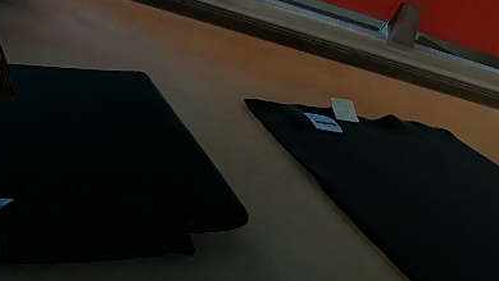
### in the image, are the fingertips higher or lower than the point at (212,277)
Higher

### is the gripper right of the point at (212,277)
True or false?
False

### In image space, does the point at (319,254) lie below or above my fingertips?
Below

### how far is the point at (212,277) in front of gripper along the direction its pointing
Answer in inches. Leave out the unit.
3.7

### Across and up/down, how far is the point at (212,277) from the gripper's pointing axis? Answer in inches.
right by 2.7 and down by 2.7

